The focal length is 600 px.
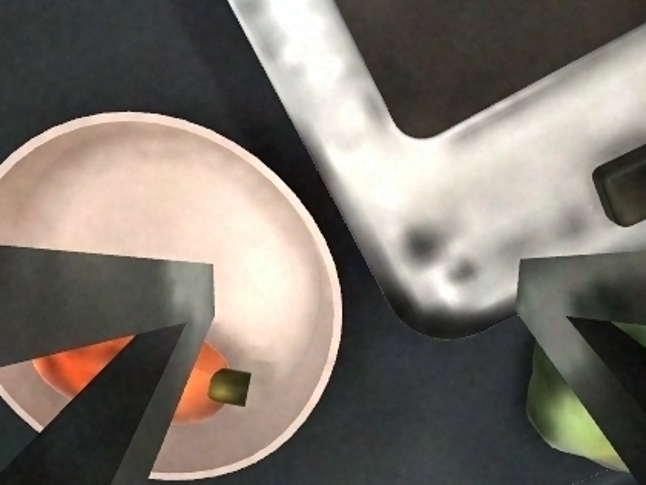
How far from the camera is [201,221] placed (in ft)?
0.696

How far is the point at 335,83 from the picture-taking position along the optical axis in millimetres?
157

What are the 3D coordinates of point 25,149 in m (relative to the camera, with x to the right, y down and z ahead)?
(-0.088, -0.027, 0.175)

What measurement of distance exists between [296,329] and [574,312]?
5.38 inches

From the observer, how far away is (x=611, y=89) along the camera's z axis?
15.8 cm

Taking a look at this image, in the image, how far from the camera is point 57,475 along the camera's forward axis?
7.1 cm

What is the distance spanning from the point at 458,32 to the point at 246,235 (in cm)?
10.0

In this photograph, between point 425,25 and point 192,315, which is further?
point 425,25

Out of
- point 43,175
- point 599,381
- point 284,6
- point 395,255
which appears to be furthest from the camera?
point 43,175

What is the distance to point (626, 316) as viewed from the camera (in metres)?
0.082

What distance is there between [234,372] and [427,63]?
0.393 ft

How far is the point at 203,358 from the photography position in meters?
0.206

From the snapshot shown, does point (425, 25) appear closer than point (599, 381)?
No

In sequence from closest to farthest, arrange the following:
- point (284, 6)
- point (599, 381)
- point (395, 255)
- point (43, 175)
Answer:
1. point (599, 381)
2. point (284, 6)
3. point (395, 255)
4. point (43, 175)

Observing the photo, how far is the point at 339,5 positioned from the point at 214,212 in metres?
0.089

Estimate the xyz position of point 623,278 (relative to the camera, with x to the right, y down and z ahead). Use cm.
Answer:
(4.0, 0.5, 8.2)

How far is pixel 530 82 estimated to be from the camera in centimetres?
15.9

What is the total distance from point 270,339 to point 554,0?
14.6 cm

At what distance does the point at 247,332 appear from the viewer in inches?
8.89

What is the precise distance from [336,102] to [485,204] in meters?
0.050

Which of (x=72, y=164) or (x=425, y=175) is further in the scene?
(x=72, y=164)

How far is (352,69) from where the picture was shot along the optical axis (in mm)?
156

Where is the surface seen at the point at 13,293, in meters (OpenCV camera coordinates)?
(-0.025, 0.004, 0.048)
